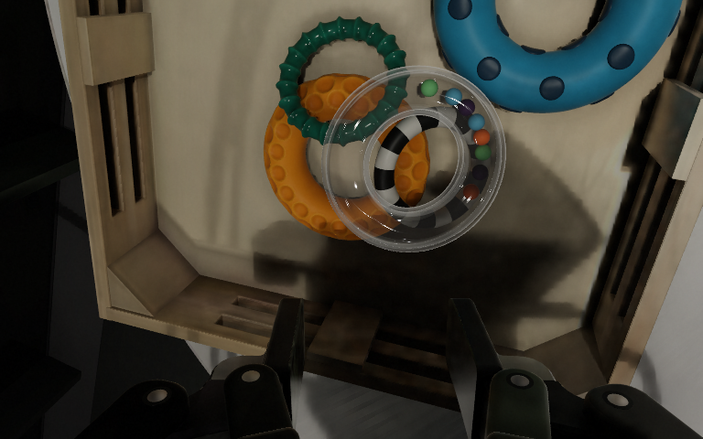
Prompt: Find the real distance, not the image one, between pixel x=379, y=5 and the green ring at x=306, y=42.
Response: 0.039m

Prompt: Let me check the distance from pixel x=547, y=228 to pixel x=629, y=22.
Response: 0.105m

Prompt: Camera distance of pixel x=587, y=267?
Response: 0.274m

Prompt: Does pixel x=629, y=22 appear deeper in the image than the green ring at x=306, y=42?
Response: no

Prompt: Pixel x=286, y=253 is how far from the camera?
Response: 0.320m

